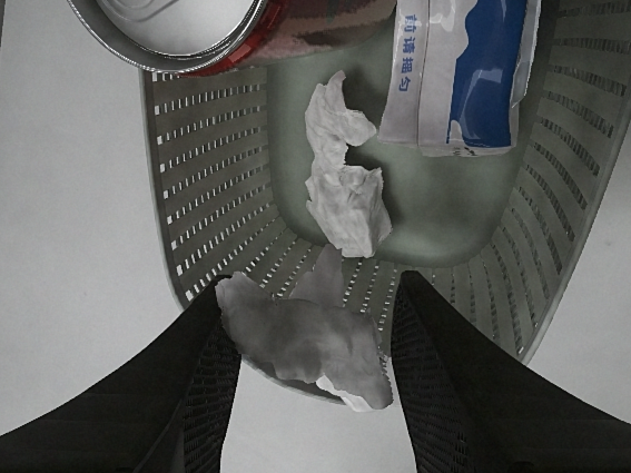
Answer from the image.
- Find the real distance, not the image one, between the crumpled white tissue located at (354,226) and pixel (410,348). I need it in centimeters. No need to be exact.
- ~14 centimeters.
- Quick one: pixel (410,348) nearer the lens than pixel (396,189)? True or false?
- True.
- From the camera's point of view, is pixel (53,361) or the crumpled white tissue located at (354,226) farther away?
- Pixel (53,361).
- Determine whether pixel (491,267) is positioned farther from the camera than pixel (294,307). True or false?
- True.
